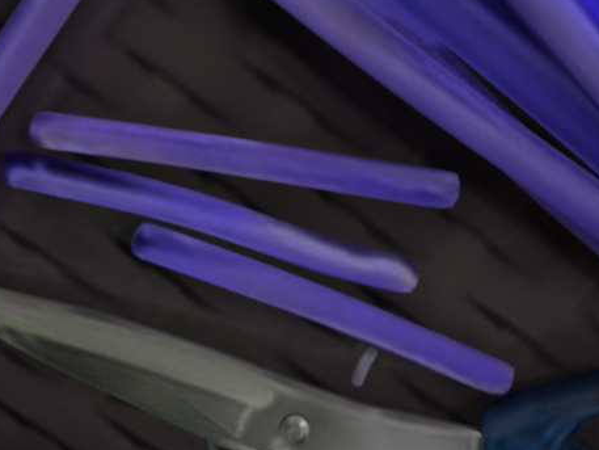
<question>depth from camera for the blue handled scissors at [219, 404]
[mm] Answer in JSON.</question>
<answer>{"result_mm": 181}</answer>
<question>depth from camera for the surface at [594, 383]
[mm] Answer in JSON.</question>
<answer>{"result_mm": 177}</answer>
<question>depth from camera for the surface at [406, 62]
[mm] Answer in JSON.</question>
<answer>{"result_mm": 159}</answer>
